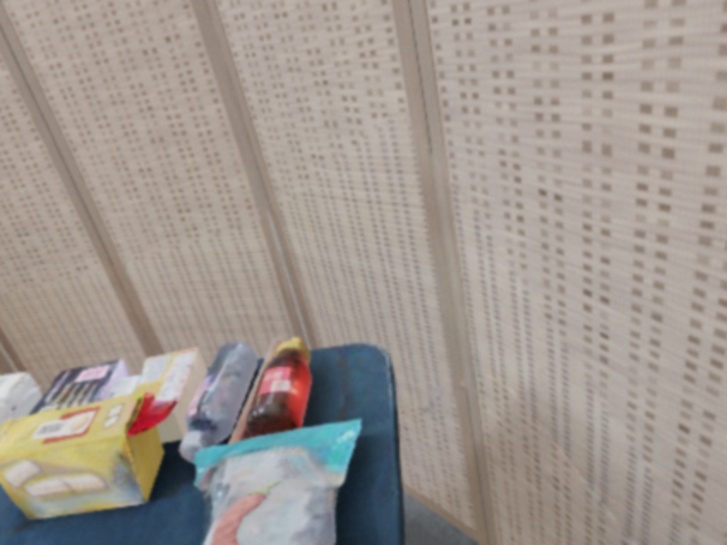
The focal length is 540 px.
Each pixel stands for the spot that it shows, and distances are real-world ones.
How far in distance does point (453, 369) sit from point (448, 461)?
0.290 meters

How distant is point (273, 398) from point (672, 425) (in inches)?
17.05

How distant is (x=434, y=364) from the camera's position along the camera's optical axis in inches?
40.69

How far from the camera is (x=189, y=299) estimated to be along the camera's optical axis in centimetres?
141.5

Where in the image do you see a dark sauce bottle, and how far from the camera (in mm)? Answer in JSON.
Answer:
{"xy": [294, 384], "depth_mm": 570}

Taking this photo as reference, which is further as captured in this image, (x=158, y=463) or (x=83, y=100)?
(x=83, y=100)

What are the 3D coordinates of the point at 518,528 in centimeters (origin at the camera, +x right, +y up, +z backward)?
(29.8, -49.6, -103.3)

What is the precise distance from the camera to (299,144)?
3.381ft

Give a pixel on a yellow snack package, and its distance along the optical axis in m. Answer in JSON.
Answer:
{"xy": [69, 461], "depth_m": 0.503}

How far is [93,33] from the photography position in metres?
1.120

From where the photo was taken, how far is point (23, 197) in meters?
1.358

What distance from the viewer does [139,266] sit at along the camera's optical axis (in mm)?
1403

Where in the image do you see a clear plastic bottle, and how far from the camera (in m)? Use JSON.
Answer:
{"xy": [213, 417], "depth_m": 0.557}

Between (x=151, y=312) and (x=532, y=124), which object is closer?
(x=532, y=124)

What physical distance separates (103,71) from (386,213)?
71.4 cm

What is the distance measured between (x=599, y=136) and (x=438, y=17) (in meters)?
0.262

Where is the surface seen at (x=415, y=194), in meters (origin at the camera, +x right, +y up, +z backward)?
(0.080, 0.120, -0.862)

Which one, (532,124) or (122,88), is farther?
(122,88)

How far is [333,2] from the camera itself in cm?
80.7

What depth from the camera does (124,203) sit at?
1.314 meters
